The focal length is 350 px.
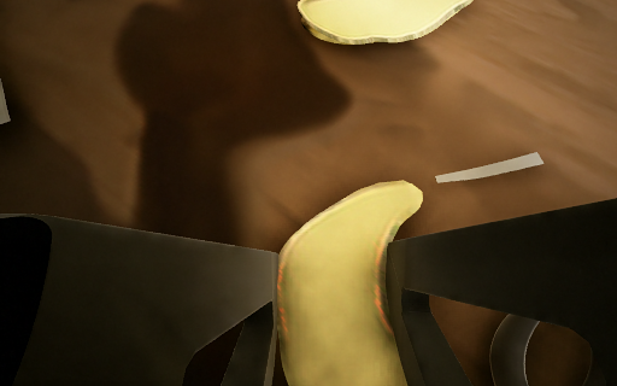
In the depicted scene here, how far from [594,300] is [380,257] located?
61mm

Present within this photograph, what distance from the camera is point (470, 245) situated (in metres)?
0.045

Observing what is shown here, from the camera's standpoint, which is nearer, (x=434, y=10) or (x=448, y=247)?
(x=448, y=247)

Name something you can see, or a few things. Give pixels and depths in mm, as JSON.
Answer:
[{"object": "thin white offcut", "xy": [470, 174], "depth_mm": 113}]

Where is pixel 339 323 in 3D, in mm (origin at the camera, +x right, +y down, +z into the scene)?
(7, 30, 82)

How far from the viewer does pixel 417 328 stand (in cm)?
6.9

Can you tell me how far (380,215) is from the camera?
90mm

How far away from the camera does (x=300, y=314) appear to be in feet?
0.269

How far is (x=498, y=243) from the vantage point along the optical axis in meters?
0.039

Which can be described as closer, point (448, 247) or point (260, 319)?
point (448, 247)

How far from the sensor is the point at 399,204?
3.54 inches

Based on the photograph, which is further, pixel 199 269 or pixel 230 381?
pixel 230 381

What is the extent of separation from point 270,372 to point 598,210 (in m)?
0.063

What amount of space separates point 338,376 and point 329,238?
0.031 metres

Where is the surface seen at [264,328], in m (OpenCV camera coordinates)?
(-0.009, 0.028, 0.072)

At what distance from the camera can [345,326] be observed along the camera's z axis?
0.081m

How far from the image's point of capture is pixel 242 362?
66 mm

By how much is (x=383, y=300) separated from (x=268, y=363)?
1.22 inches
